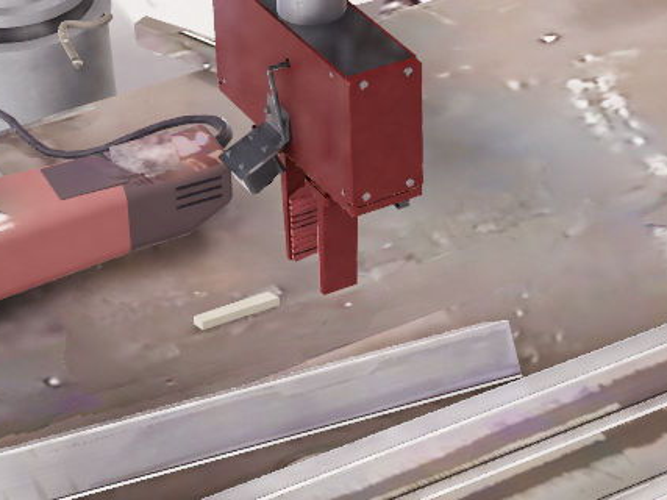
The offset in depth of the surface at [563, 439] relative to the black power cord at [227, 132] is -0.2 meters.
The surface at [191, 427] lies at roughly 1.3 meters from the camera.
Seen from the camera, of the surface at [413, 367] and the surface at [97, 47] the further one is the surface at [97, 47].
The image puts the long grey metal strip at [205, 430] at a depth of 1.3 meters.
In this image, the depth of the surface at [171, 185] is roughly 1.4 meters.
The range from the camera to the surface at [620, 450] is 1.3 meters.
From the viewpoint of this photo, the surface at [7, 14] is 1.8 meters away.
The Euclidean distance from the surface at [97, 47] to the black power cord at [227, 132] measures 0.4 meters.
